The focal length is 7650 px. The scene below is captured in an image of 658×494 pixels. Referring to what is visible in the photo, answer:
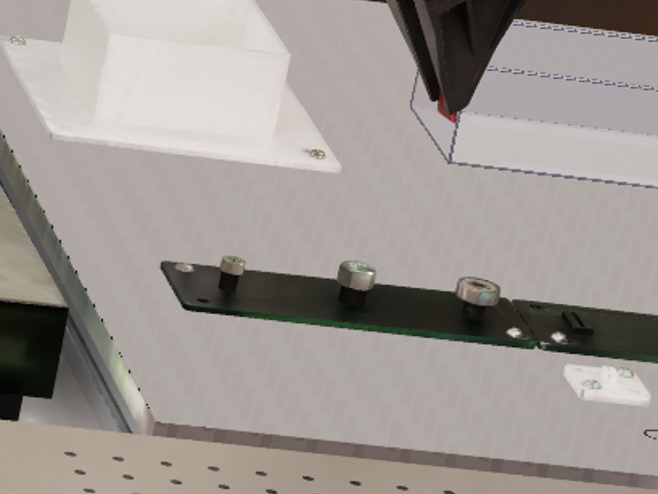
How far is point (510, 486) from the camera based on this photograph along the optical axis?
392.9 cm

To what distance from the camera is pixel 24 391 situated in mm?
4021

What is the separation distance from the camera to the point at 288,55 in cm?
437.8

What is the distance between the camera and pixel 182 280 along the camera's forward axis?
13.526ft

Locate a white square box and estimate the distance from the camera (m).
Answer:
(121,53), 4.355 m

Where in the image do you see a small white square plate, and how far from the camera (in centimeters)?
[623,388], 408.7 centimeters

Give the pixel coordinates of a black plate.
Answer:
[475,324]

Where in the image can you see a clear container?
(628, 100)

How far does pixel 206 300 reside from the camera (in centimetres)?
410.0

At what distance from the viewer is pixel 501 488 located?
3.92m

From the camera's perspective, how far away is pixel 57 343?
4.02 m
